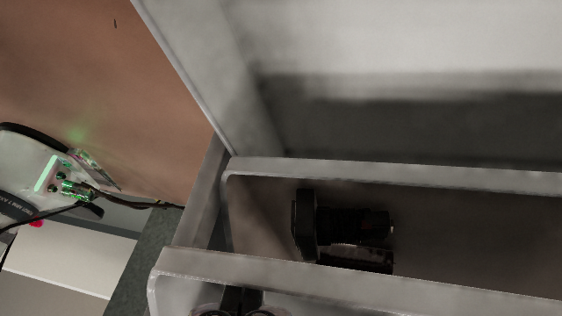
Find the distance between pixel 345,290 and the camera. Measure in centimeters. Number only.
12.4
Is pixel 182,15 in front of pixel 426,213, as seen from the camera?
Yes
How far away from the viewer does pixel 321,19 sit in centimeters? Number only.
19.2
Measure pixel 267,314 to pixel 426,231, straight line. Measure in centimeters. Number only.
16.7
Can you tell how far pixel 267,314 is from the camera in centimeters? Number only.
11.2
